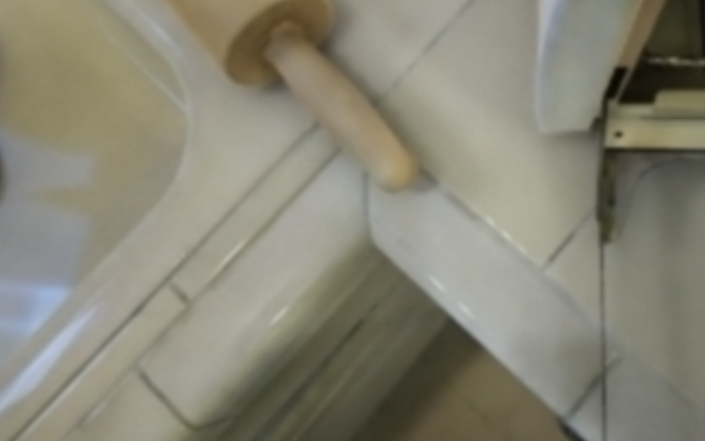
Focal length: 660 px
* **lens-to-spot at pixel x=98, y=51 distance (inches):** 23.4
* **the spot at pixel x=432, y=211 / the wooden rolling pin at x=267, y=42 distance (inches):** 4.2
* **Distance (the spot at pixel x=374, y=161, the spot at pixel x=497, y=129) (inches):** 2.6
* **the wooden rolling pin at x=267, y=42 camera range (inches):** 11.8
